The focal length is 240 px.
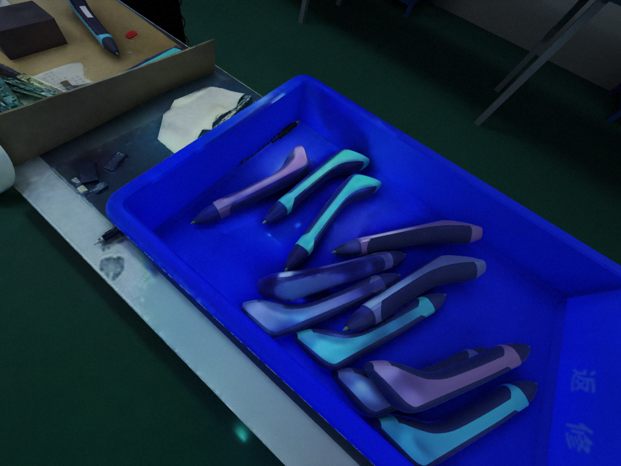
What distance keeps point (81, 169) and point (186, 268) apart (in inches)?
8.21

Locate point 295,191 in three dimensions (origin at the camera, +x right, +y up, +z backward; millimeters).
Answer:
(-22, 49, -286)

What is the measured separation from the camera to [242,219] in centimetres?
27.3

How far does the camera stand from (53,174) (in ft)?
0.770

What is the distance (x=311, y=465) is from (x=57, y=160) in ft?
1.328

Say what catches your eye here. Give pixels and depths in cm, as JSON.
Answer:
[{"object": "pink pen", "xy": [499, 358], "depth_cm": 24.1}, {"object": "turquoise pen", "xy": [315, 345], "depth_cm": 21.3}]

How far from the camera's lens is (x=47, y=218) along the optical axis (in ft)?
0.701

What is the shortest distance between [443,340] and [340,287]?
11.8 cm

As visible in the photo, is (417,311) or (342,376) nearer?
(342,376)

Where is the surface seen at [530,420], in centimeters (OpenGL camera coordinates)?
(20.3, -17.8, -26.3)

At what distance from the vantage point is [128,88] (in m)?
0.279

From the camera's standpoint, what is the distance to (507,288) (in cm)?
33.0

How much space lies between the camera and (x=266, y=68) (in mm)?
1631

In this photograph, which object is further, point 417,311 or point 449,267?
point 449,267

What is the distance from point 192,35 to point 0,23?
1.789 m

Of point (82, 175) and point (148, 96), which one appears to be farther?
point (148, 96)

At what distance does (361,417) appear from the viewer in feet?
0.720

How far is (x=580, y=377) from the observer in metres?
0.272
